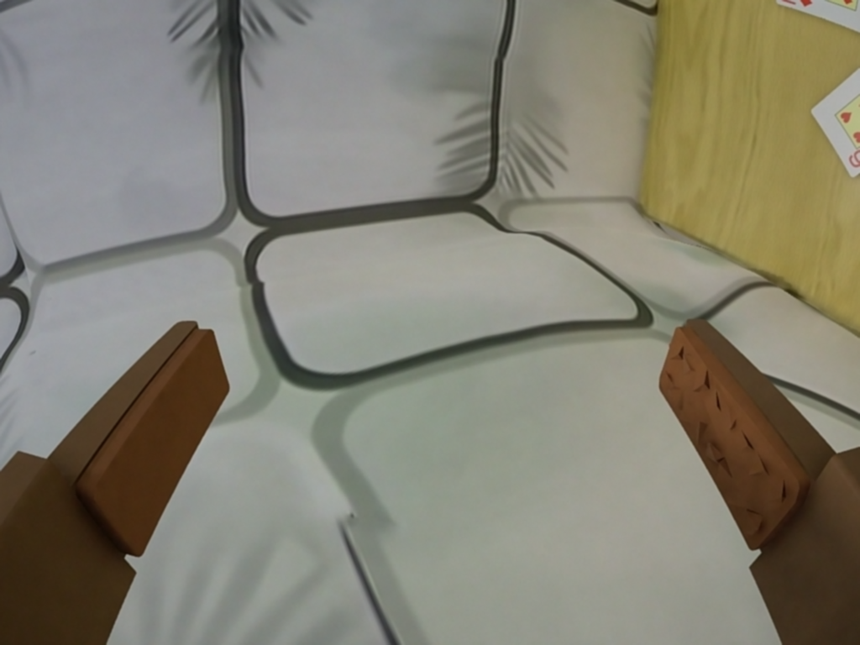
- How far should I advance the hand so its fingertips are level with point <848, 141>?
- Roughly 18.5 centimeters ahead of the tips.
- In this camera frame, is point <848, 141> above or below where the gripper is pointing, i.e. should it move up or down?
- Should be up.
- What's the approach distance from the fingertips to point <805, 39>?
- 22.7 centimeters forward.
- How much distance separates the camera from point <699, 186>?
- Close to 34.5 centimeters.
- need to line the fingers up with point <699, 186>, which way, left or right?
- Should be right.
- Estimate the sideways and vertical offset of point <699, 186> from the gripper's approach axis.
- Move 24.7 centimeters right and 1.9 centimeters down.
